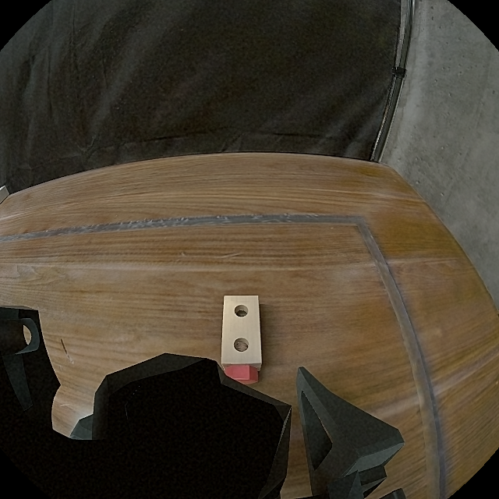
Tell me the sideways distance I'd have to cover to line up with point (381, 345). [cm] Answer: Right: 14 centimeters
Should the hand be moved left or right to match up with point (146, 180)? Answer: Left
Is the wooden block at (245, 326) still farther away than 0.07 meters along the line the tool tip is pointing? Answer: No
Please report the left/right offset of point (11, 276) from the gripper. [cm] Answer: Left: 41 centimeters
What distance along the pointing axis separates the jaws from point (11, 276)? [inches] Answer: About 4 inches
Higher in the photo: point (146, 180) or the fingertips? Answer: Point (146, 180)
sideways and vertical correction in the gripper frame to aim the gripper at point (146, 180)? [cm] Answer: Left: 20 centimeters and up: 14 centimeters
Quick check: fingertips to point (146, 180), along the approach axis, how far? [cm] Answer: About 33 centimeters
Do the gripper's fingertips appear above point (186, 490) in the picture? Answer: Yes
